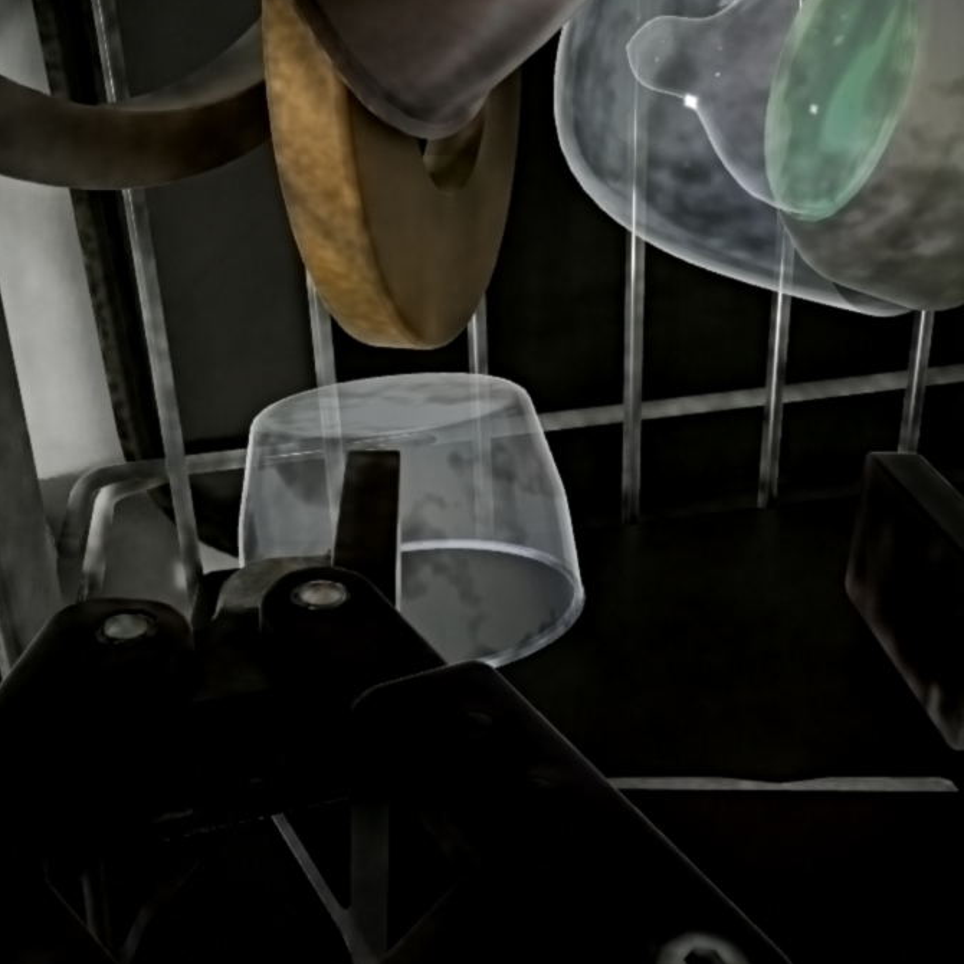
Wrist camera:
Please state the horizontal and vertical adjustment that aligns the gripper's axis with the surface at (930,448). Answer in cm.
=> right by 11.0 cm, then down by 5.4 cm
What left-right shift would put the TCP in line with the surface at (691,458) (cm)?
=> right by 4.4 cm
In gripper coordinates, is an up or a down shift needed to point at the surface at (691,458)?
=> down
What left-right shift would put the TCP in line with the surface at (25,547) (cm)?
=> left by 9.2 cm
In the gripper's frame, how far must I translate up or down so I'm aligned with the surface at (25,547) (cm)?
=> down by 2.0 cm
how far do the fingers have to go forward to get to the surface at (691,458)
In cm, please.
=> 13.2 cm
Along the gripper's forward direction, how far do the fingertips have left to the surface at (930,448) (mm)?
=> 140 mm
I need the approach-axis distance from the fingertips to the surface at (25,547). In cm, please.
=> 2.3 cm
